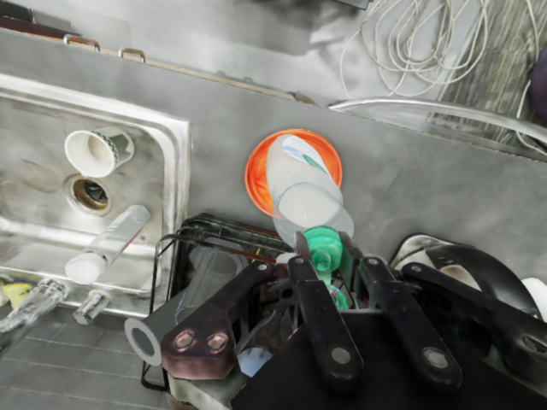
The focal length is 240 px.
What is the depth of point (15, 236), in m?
0.60
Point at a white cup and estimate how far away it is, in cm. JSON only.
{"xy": [86, 146], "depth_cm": 47.7}
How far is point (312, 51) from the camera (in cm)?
105.9
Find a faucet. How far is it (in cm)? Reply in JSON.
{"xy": [29, 312], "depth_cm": 47.0}
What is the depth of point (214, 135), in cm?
38.2
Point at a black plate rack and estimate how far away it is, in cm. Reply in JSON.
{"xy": [235, 251], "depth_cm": 33.3}
